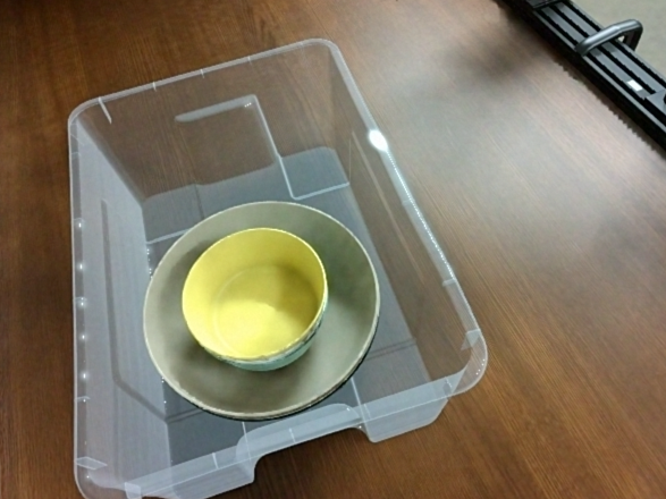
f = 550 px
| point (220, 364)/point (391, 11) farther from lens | point (391, 11) |
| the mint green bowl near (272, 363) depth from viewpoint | 43.3 cm |
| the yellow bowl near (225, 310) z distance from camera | 48.8 cm |
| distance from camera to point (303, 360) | 48.0 cm |
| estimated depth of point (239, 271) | 50.3 cm |
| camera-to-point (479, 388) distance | 48.0 cm |
